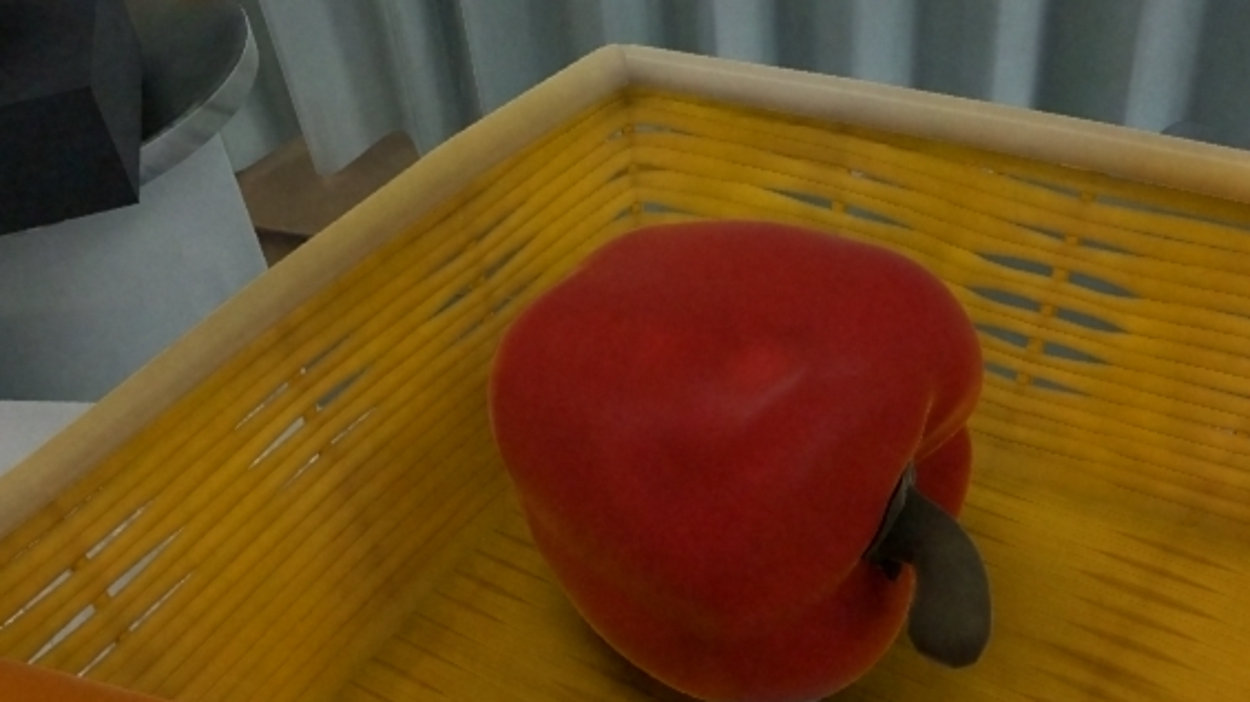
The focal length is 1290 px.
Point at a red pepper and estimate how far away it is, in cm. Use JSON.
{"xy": [742, 408], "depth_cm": 16.3}
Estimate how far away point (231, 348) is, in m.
0.208
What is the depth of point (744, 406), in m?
0.163
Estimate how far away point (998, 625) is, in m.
0.218
